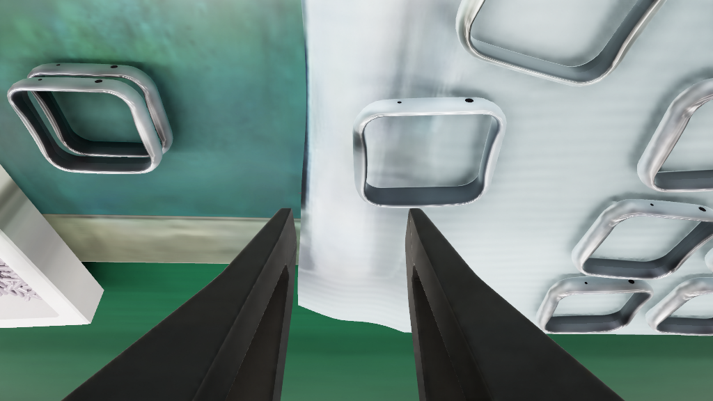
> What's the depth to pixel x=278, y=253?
The camera sees pixel x=278, y=253 at a depth of 8.3 cm.
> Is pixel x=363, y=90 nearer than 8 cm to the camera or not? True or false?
False
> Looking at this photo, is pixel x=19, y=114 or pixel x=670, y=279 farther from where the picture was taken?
Measured from the camera, the farther of pixel x=19, y=114 and pixel x=670, y=279 is pixel x=670, y=279.
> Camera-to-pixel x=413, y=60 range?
The scene depth at pixel x=413, y=60 is 11.2 cm.
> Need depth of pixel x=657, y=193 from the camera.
The depth of pixel x=657, y=193 is 14.2 cm.
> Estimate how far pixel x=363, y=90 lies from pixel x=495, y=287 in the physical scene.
A string stretched from pixel x=495, y=287 to pixel x=363, y=90 would measure 11.8 cm.
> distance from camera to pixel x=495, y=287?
From the lens, pixel x=495, y=287 is about 18.3 cm away.
